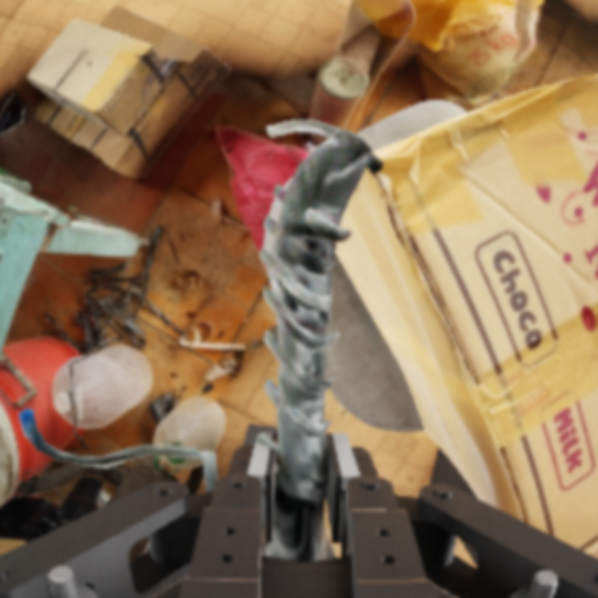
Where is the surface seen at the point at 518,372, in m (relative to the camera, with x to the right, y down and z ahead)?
(0.126, 0.039, 0.243)

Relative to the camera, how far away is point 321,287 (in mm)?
138

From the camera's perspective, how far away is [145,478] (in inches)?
36.82

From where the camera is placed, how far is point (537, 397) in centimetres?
24.4

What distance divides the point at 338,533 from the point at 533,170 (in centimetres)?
22.4

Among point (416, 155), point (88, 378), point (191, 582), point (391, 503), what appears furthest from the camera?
point (88, 378)

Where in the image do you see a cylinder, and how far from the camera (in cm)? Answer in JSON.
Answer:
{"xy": [333, 100], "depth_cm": 87.8}

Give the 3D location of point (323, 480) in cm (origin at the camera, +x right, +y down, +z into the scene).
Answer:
(0.8, 5.5, 13.4)

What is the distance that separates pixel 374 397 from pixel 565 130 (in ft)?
1.44

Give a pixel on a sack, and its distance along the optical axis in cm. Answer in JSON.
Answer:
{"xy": [459, 43], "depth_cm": 90.2}

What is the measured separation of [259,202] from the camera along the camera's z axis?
103.9 cm

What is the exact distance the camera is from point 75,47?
32.27 inches

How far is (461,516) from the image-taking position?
9.3 cm

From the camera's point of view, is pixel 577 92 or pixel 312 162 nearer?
pixel 312 162

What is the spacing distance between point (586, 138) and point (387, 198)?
0.14 m

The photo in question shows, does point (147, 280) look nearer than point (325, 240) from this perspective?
No

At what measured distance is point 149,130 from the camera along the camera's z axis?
3.508 ft

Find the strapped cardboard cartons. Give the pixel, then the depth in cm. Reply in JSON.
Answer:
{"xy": [164, 119], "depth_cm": 110.4}

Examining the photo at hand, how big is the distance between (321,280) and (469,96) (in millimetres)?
1306

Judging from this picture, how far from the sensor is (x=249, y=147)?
1037 millimetres
